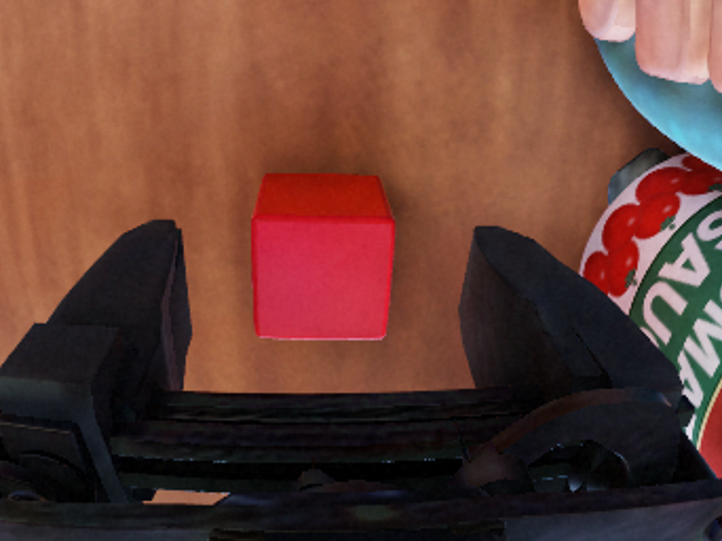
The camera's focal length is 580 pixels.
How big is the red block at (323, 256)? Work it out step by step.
Real size ≈ 3.9 cm
Endpoints: (323, 173), (323, 339)
Size in pixels = 339 - 173 = 166 px
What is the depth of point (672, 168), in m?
0.132
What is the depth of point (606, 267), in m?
0.135
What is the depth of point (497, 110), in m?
0.135
